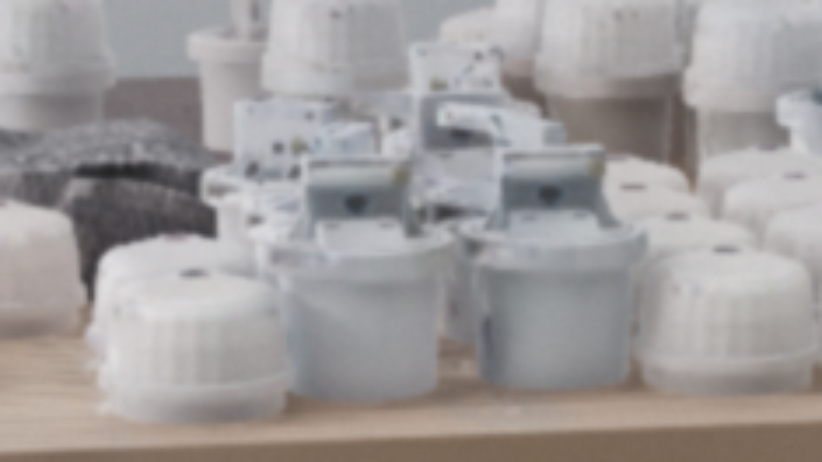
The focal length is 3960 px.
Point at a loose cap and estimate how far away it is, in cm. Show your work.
Position in the image: (187, 334)
Edges: (108, 348), (286, 348)
Span in the image = 286 - 108 = 178 px
True span ≈ 4.4 cm
Distance from the camera = focal length * true span / span in the image = 3960 * 4.4 / 178 = 97.9 cm
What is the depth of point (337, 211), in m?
1.011
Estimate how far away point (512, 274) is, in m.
1.005
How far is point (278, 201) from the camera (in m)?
1.067
